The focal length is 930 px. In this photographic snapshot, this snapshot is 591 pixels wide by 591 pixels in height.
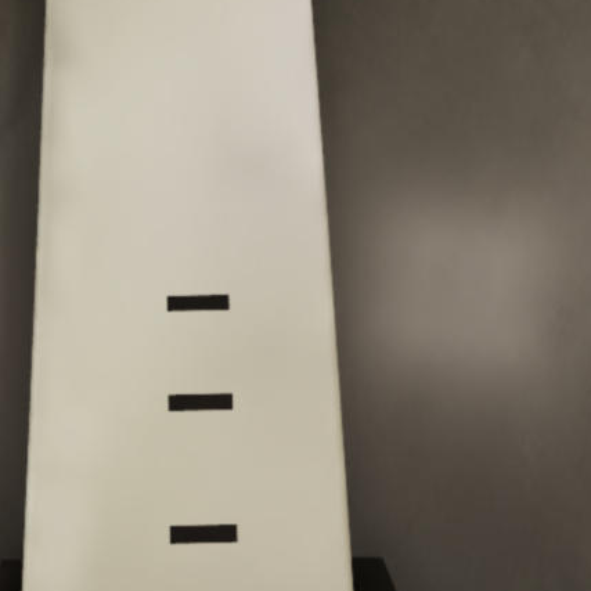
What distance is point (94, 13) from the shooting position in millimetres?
128

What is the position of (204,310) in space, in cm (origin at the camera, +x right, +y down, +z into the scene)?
(-1.2, 0.2, 12.0)

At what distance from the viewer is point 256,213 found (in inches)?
4.86

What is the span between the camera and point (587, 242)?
172mm

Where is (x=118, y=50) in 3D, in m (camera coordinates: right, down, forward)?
(-0.025, -0.035, 0.127)

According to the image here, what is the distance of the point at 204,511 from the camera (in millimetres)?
114

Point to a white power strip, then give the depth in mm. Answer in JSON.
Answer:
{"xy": [219, 226], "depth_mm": 122}

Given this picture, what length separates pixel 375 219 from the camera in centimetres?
16.8

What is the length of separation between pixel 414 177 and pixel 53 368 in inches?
3.19

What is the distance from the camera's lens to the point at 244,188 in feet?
0.407

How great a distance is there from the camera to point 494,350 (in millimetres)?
167

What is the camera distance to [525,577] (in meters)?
0.162

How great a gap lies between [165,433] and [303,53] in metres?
0.056

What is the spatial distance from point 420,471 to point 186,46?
81mm

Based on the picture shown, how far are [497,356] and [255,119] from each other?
6.6 cm
